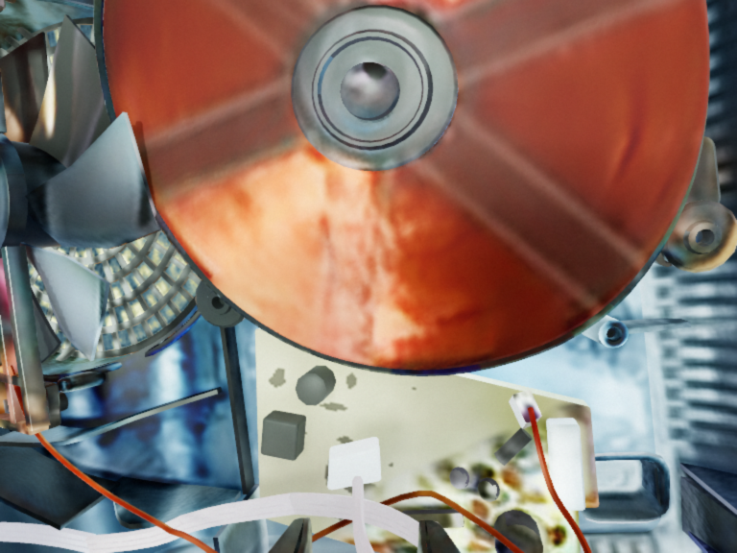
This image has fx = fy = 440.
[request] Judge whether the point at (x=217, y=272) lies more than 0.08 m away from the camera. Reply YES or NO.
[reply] YES
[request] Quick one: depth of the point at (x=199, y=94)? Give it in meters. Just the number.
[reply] 0.115
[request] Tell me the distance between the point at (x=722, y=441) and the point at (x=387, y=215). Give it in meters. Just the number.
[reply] 0.112
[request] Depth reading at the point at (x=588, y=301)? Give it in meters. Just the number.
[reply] 0.106
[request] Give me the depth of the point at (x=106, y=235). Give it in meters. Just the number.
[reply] 0.128
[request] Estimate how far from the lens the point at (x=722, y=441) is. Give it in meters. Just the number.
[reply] 0.122
